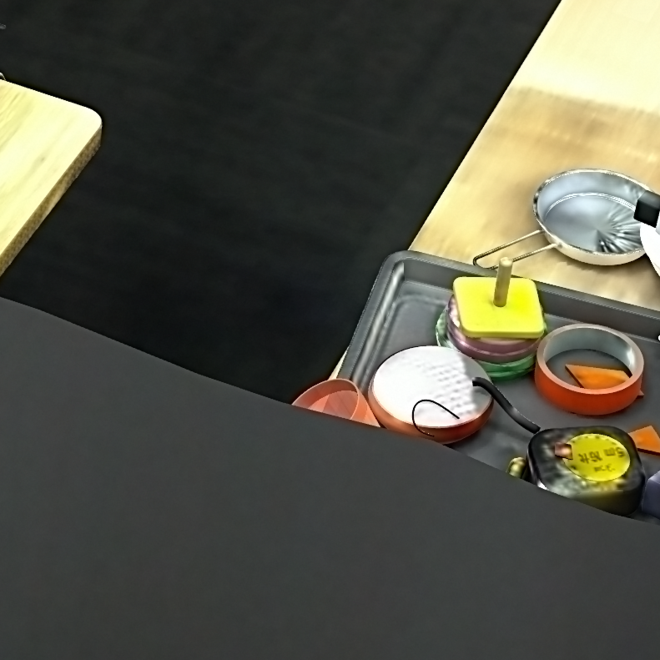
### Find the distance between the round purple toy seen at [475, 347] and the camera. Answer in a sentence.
The range from the camera to the round purple toy seen at [475, 347] is 2.85 m.

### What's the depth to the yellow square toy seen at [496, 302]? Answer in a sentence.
The camera's distance to the yellow square toy seen at [496, 302] comes out to 2.86 m.

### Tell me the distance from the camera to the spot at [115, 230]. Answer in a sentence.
The range from the camera to the spot at [115, 230] is 4.10 m.

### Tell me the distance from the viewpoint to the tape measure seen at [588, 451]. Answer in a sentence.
The tape measure seen at [588, 451] has a depth from the camera of 2.77 m.

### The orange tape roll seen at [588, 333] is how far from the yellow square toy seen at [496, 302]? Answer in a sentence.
The distance from the yellow square toy seen at [496, 302] to the orange tape roll seen at [588, 333] is 0.09 m.

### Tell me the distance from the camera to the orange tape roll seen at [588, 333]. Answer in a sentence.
The distance between the lens and the orange tape roll seen at [588, 333] is 2.90 m.

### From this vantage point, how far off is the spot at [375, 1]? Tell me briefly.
The spot at [375, 1] is at a depth of 4.51 m.

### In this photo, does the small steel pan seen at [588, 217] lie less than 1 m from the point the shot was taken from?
No

